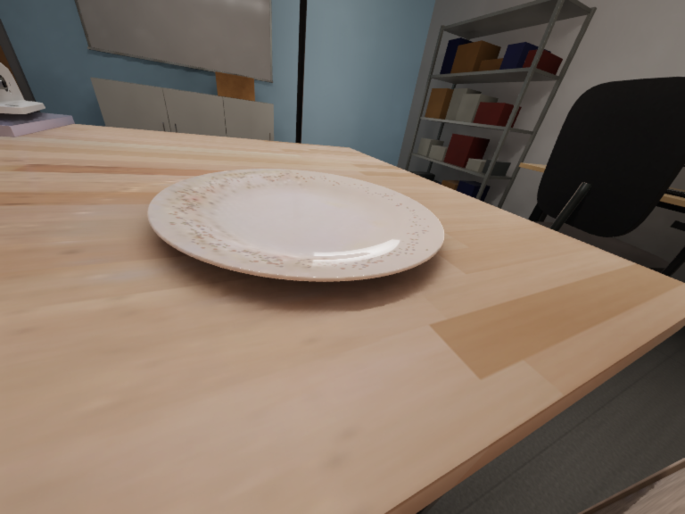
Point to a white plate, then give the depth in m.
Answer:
(336, 214), 0.256 m

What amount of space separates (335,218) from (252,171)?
0.139 metres

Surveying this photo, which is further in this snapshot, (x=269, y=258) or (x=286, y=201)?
(x=286, y=201)

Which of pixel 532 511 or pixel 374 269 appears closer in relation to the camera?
pixel 374 269

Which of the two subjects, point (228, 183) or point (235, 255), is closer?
point (235, 255)

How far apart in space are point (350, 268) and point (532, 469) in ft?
3.535

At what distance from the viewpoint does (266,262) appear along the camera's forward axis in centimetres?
14.1

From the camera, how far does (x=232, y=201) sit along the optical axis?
0.246 meters

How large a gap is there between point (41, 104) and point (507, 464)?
147.7 cm

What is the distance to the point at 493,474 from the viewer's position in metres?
0.741

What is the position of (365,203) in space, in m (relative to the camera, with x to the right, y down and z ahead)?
(0.027, -0.065, 0.295)

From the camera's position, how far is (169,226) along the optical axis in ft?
0.529

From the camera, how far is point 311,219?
23.7 centimetres

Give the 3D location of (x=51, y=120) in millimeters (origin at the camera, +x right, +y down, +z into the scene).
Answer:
(-533, -251, 448)

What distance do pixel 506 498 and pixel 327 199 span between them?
0.981m

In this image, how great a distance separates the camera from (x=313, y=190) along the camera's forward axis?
0.313 m

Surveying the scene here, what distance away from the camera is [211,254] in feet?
0.453

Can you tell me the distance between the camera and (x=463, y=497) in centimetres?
68.5
